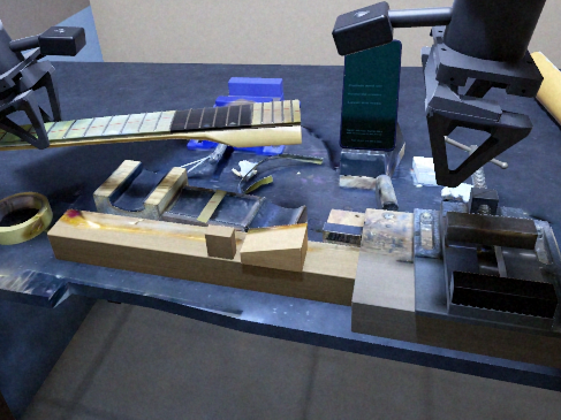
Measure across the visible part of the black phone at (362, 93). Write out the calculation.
Real span ≈ 7.3 cm
Endpoints: (342, 92), (398, 95)
Span in pixels = sqrt((398 - 342)^2 + (95 - 92)^2) = 56 px
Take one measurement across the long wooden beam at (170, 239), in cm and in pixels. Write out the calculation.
Real span ≈ 37.0 cm
Endpoints: (57, 221), (356, 269)
Span in pixels = sqrt((356 - 57)^2 + (269 - 221)^2) = 303 px
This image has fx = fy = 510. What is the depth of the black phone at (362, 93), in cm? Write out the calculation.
Distance = focal length * real span / span in pixels = 510 * 7.3 / 56 = 66.5 cm
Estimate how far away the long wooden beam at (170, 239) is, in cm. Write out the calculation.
Distance = focal length * real span / span in pixels = 510 * 37.0 / 303 = 62.3 cm
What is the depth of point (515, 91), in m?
0.34
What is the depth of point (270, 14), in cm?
140.5
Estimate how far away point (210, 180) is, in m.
0.78
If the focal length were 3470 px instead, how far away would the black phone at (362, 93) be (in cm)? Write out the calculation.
Distance = focal length * real span / span in pixels = 3470 * 7.3 / 56 = 452.3 cm
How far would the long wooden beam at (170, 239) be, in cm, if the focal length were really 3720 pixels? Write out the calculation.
Distance = focal length * real span / span in pixels = 3720 * 37.0 / 303 = 454.3 cm
